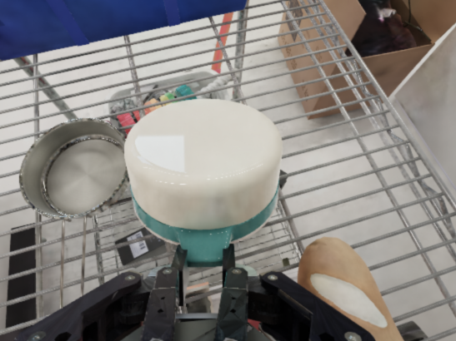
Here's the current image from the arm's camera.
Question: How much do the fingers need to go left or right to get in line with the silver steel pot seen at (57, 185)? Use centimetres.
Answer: 15.0 centimetres to the left.

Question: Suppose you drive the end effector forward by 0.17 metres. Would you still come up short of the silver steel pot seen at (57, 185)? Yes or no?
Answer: No.

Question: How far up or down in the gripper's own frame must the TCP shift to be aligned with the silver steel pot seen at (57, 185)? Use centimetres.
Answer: 3.1 centimetres up.

